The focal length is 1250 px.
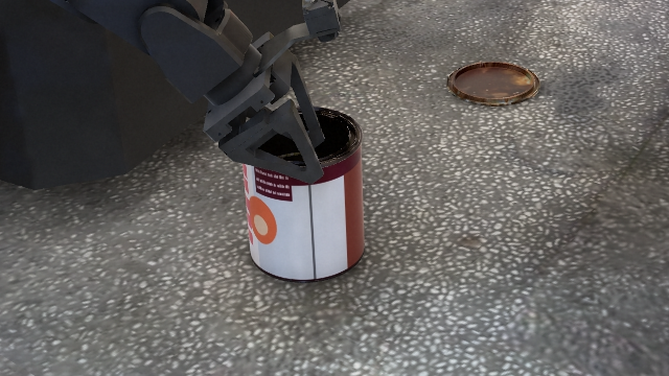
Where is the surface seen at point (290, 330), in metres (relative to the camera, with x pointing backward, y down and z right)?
(-1.068, 0.122, -0.038)

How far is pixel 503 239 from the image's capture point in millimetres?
1169

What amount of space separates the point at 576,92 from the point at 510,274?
1.198 ft

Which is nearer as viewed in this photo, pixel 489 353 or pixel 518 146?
pixel 489 353

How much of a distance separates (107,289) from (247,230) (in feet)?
0.492

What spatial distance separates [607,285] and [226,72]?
391mm

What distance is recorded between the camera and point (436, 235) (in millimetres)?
1180

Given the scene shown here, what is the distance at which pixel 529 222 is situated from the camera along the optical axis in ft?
3.908

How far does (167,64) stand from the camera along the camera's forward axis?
38.24 inches

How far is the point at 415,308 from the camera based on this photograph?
108.6 cm

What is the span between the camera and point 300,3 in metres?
1.431

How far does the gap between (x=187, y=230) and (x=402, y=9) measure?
0.549 metres

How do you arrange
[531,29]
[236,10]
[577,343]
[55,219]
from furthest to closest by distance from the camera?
[531,29]
[236,10]
[55,219]
[577,343]

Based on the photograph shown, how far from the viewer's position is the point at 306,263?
111.3cm

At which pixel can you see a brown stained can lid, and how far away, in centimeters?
(478, 77), 145.0 centimeters

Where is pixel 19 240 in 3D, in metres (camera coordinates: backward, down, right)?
(-1.206, 0.051, -0.304)

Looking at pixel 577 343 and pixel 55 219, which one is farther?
pixel 55 219

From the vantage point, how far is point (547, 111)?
4.528 ft
